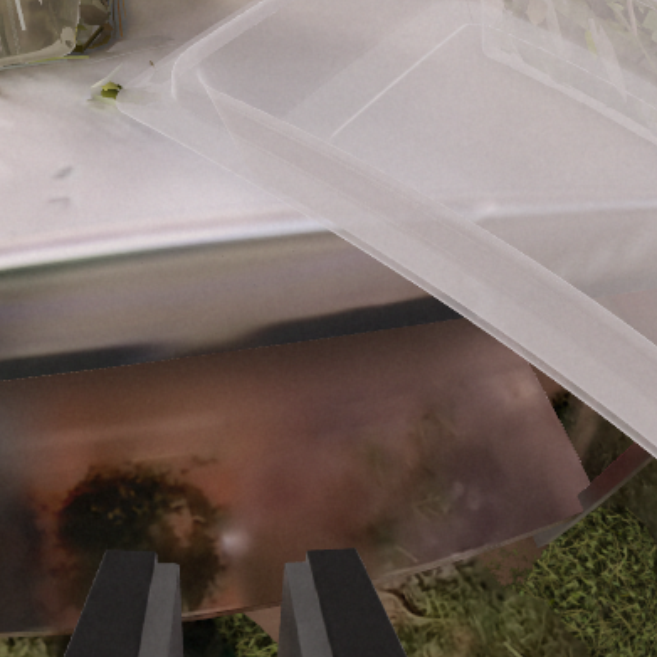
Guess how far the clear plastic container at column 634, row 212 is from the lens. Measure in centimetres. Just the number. 8.9
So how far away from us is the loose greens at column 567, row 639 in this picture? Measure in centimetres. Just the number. 73.4
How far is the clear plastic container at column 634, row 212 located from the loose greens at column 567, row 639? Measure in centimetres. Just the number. 88.1
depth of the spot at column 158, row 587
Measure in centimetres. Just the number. 5.8
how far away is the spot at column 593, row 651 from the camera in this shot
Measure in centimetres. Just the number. 71.4
